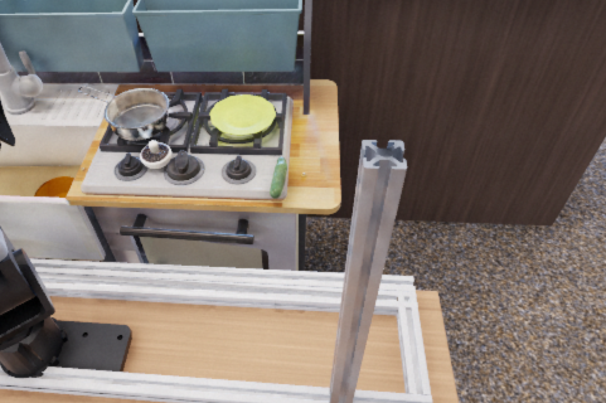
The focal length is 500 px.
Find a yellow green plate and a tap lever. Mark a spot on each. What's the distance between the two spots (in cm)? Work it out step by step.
Yellow green plate: at (247, 113), depth ~ 75.0 cm
Tap lever: at (33, 81), depth ~ 82.0 cm
Difference across the image ~ 35.9 cm
Depth difference = 82.0 - 75.0 = 7.0 cm
Distance = sqrt(difference across the image**2 + depth difference**2) = sqrt(35.9**2 + 7.0**2) = 36.6 cm
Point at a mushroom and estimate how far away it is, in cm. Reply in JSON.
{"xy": [158, 150], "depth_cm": 70.5}
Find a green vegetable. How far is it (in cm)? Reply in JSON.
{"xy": [280, 165], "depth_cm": 67.3}
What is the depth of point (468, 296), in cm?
113.1
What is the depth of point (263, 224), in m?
0.710
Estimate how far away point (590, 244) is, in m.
1.200
